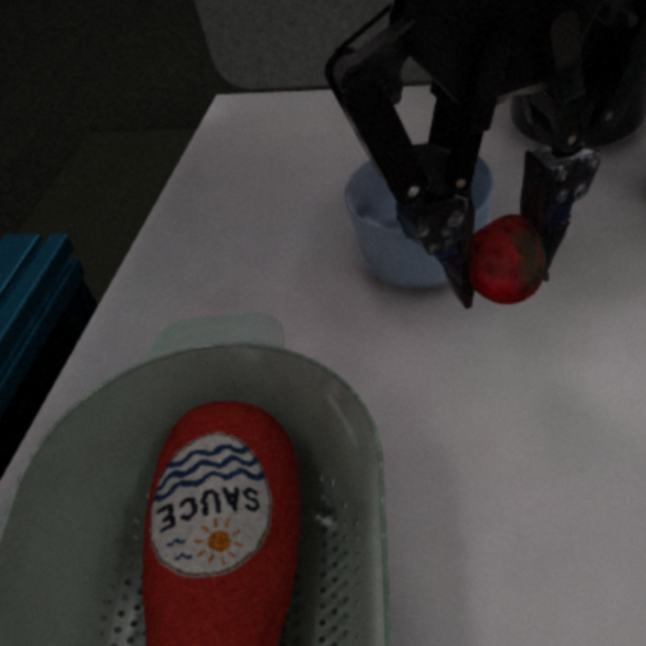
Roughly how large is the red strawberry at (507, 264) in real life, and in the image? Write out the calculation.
Actual span ≈ 4.3 cm
Opposite edges: (507, 214), (507, 304)
Apparent span = 304 - 214 = 90 px
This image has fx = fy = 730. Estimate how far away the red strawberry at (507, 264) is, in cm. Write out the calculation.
Distance from the camera = focal length * actual span / apparent span = 730 * 4.3 / 90 = 34.9 cm
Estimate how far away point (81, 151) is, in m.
1.901
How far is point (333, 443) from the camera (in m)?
0.408
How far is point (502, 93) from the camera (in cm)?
27.9
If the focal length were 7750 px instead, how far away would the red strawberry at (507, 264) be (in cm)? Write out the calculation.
Distance from the camera = focal length * actual span / apparent span = 7750 * 4.3 / 90 = 370.3 cm
